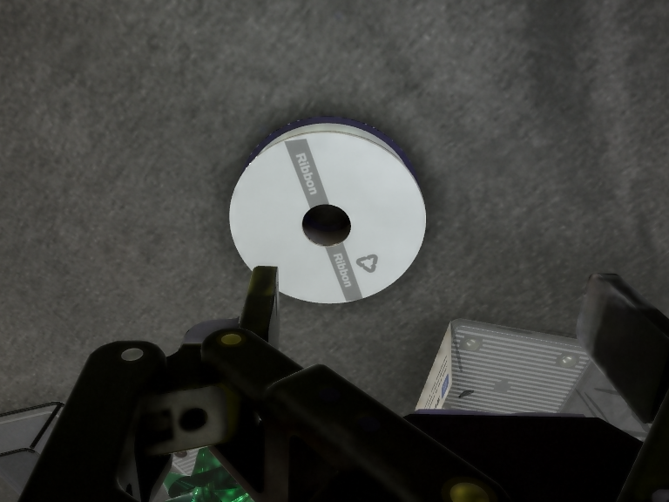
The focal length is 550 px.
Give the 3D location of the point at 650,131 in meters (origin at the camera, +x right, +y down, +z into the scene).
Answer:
(0.128, -0.049, 0.230)

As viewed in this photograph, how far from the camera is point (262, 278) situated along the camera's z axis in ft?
0.470

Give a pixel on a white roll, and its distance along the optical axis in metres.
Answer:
(358,161), 0.219 metres

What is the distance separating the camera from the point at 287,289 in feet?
0.834

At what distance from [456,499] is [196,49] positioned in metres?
0.197

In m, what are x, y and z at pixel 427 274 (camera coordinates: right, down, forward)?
(0.045, 0.011, 0.271)

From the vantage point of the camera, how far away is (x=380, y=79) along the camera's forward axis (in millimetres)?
221

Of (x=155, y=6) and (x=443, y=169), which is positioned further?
(x=443, y=169)

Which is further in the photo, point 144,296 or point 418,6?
point 144,296

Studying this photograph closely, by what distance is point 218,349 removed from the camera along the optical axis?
0.350 feet

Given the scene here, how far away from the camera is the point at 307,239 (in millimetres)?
239

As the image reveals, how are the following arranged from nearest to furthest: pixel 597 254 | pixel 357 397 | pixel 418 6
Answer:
pixel 357 397 → pixel 418 6 → pixel 597 254

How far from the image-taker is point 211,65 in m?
0.220

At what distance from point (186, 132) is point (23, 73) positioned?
6.9 cm

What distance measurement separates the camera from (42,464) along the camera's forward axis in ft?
0.254

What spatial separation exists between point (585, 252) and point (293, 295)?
0.137 m

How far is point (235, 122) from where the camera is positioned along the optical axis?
0.233m
